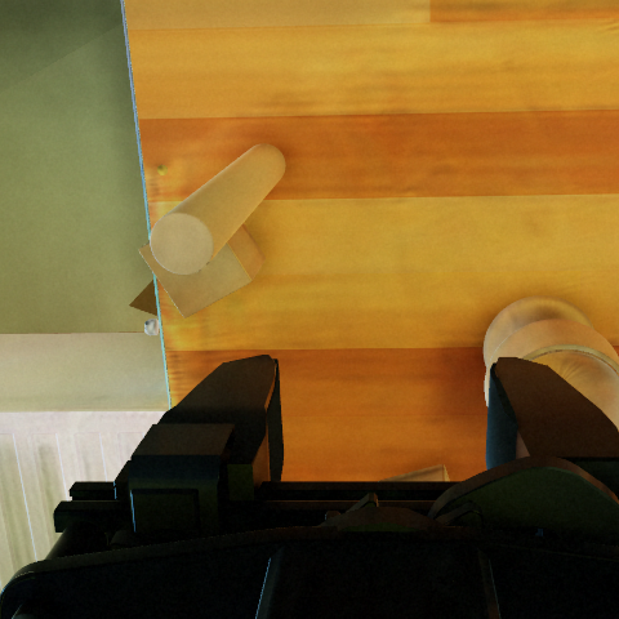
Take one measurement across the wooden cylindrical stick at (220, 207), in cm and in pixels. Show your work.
Real size ≈ 1.5 cm
Endpoints: (199, 186), (239, 226)
Size in the image = √((239 - 199)² + (226 - 186)²) = 57 px
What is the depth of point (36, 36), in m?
0.387
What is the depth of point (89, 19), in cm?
38.4
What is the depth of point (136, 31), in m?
0.296
